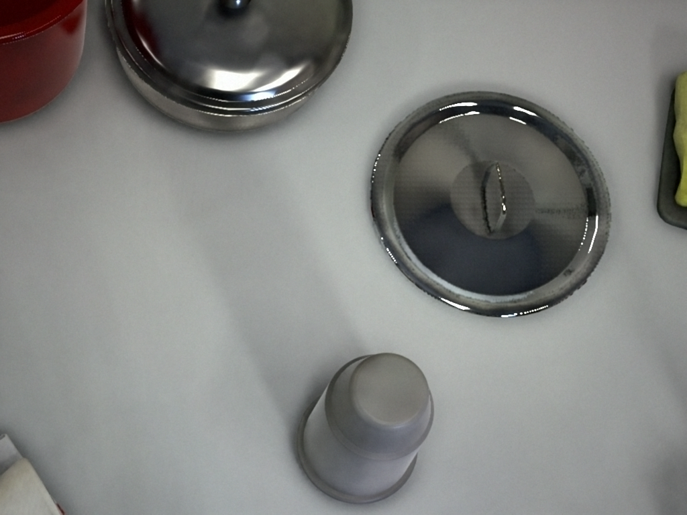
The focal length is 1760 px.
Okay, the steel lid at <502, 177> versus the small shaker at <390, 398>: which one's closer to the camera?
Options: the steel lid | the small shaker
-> the small shaker
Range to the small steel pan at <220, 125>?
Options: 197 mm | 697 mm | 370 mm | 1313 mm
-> 697 mm
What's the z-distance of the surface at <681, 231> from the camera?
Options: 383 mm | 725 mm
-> 725 mm
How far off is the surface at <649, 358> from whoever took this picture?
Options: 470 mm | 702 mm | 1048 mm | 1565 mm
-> 702 mm
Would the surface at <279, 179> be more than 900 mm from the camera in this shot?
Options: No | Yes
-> No
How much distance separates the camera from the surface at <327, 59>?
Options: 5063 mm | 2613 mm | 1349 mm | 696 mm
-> 696 mm
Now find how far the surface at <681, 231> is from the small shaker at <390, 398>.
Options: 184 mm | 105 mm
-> 184 mm
